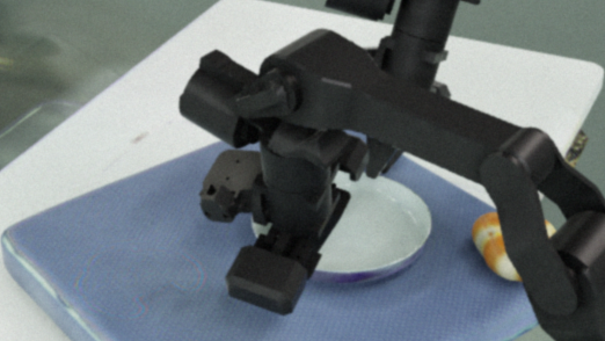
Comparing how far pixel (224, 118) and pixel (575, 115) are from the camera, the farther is pixel (575, 115).
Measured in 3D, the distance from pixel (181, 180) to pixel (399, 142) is 18 inches.
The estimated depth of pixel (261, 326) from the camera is 42 inches.
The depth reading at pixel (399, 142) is 33 inches.
